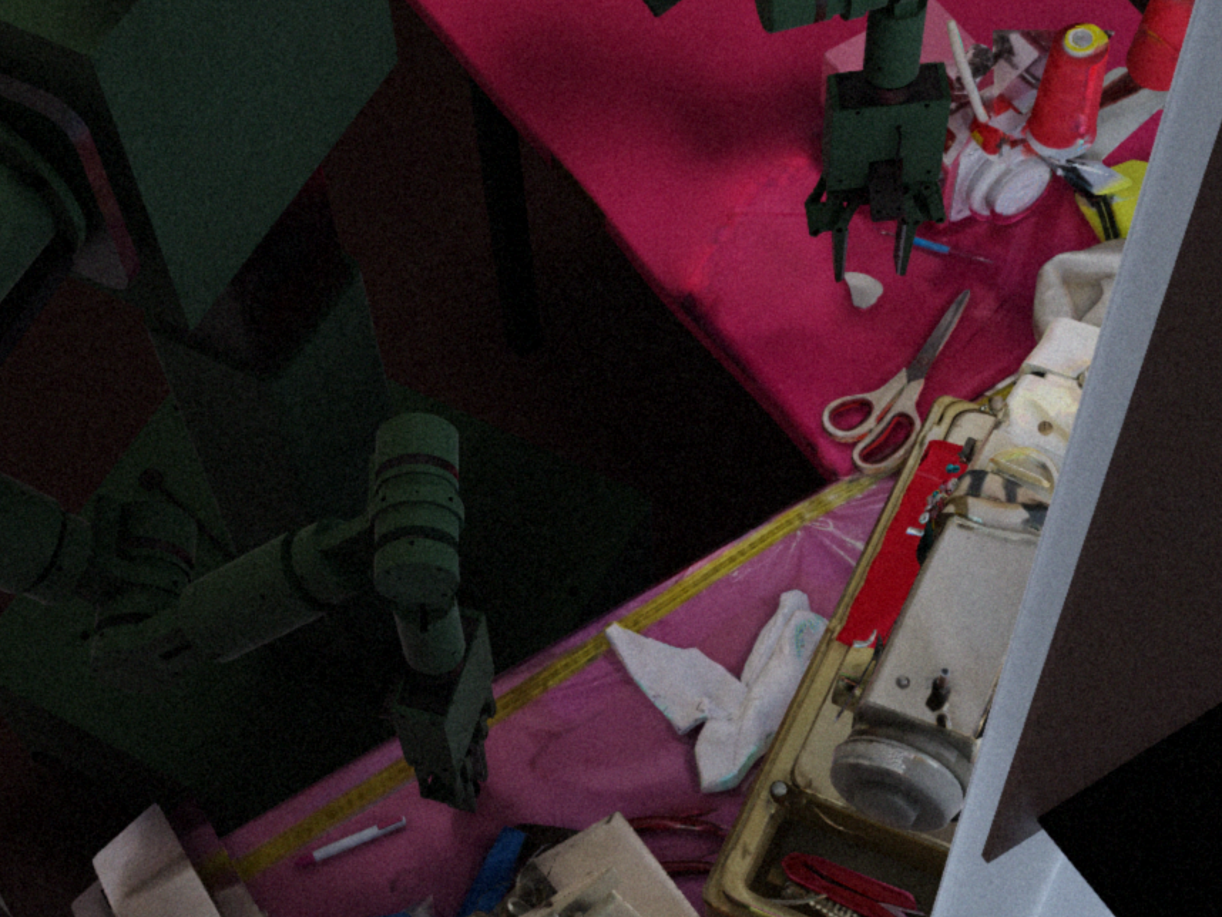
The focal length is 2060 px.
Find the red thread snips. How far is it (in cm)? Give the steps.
Position in the image: (893, 902)
Endpoints: (780, 863), (905, 912)
Span in the image = sqrt((905 - 780)^2 + (912 - 863)^2) = 134 px
Real span: about 10.0 cm
Distance = focal length * real span / span in the image = 2060 * 10.0 / 134 = 153.7 cm
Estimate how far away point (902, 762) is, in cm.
135.0
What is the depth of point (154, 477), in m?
2.353
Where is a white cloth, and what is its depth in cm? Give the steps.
Position in the image: (747, 731)
Endpoints: (662, 711), (816, 613)
Span in the image = sqrt((816 - 662)^2 + (711 - 613)^2) = 183 px
Real span: about 14.9 cm
Distance = focal length * real span / span in the image = 2060 * 14.9 / 183 = 167.7 cm
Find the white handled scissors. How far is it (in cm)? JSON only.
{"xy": [872, 437], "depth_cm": 176.8}
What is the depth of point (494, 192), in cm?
246.7
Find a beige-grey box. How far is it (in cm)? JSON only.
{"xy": [170, 896], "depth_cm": 159.2}
